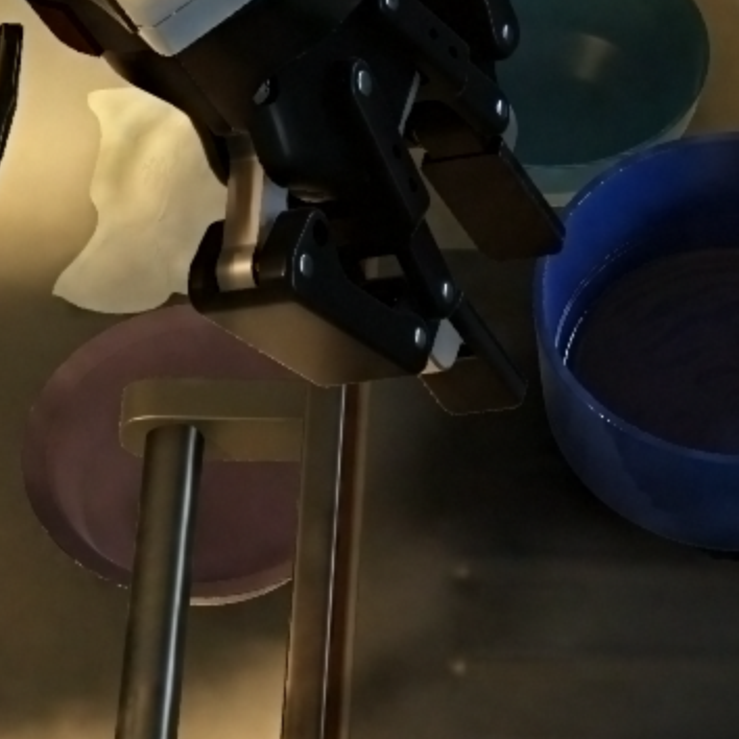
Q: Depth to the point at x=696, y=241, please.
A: 41.7 inches
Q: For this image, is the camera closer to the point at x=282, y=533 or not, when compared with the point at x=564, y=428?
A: no
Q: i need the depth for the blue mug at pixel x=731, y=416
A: 40.4 inches
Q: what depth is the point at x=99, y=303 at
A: 54.7 inches
